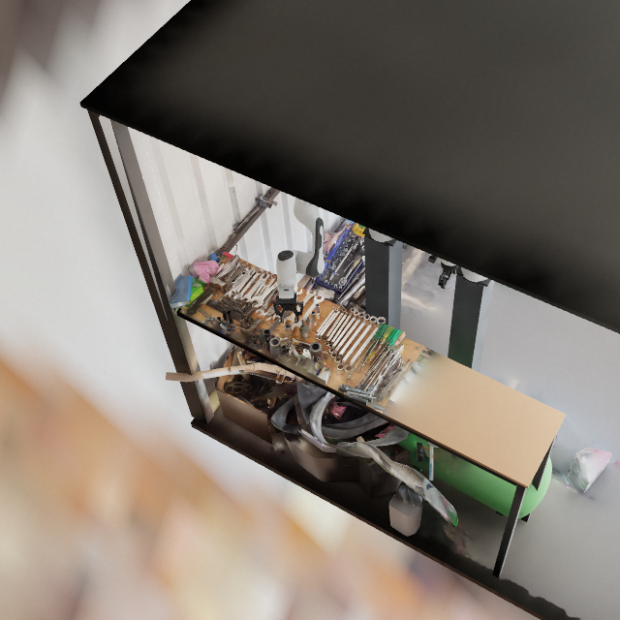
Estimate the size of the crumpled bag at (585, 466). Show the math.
Physical size ≈ 23.3 cm
Edges: (571, 485), (598, 449)
Size in the image = √((598 - 571)² + (485 - 449)²) = 45 px
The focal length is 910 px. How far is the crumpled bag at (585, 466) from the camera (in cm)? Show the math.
Distance = focal length × physical size / size in the image = 910 × 23.3 / 45 = 471.2 cm
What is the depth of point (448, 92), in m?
3.170
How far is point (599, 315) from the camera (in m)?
2.585
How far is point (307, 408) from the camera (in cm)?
471.9
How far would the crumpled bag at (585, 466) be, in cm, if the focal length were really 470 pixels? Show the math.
Distance = focal length × physical size / size in the image = 470 × 23.3 / 45 = 243.4 cm
